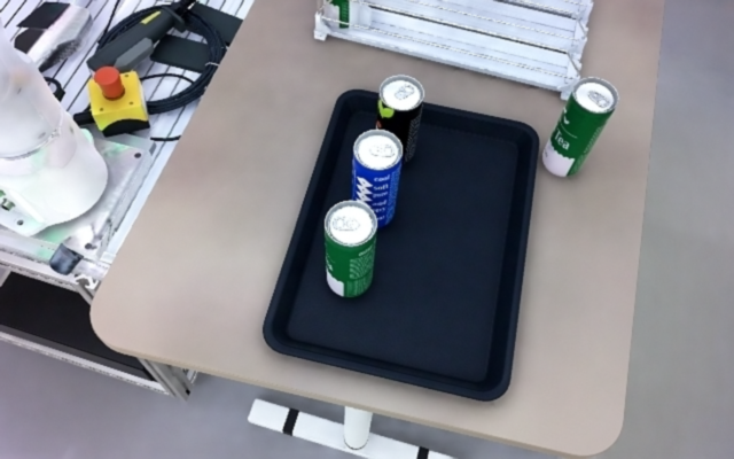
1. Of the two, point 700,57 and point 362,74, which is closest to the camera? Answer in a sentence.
Looking at point 700,57 and point 362,74, the camera sits closer to point 362,74.
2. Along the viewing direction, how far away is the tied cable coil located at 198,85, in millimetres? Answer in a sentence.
Along the camera's viewing axis, the tied cable coil located at 198,85 is 1073 mm out.
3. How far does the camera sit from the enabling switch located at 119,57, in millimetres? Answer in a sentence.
Relative to the camera, the enabling switch located at 119,57 sits at a depth of 1061 mm.
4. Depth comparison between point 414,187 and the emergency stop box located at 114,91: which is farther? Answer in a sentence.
Of point 414,187 and the emergency stop box located at 114,91, the more distant from the viewpoint is the emergency stop box located at 114,91.
